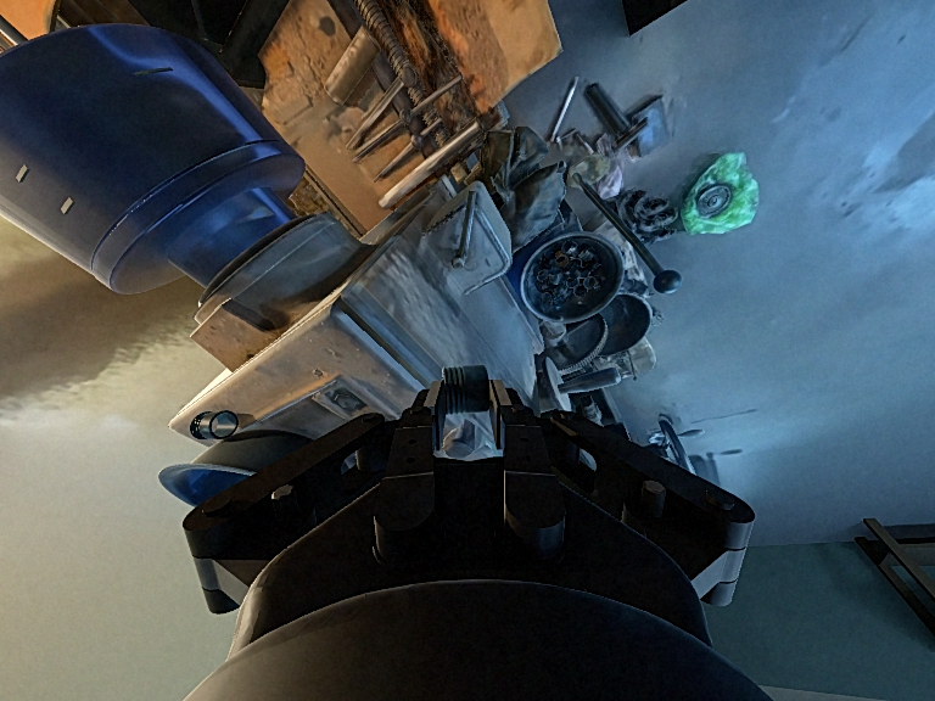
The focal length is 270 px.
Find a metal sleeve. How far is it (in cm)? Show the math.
Location: (474, 391)
Endpoints: (464, 365), (468, 413)
Size in pixels = sqrt((468 - 464)^2 + (413 - 365)^2) = 48 px
Physical size: about 2.8 cm
Distance from the camera = focal length * physical size / size in pixels = 270 * 2.8 / 48 = 15.8 cm
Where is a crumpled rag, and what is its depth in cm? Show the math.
Location: (520, 205)
Endpoints: (489, 177), (558, 208)
Size in pixels = sqrt((558 - 489)^2 + (208 - 177)^2) = 76 px
Physical size: about 13.0 cm
Distance from the camera = focal length * physical size / size in pixels = 270 * 13.0 / 76 = 46.2 cm
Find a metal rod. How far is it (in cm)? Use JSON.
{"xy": [404, 79], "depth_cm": 47.5}
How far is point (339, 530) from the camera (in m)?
0.06
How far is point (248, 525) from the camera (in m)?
0.07
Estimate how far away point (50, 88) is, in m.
0.16
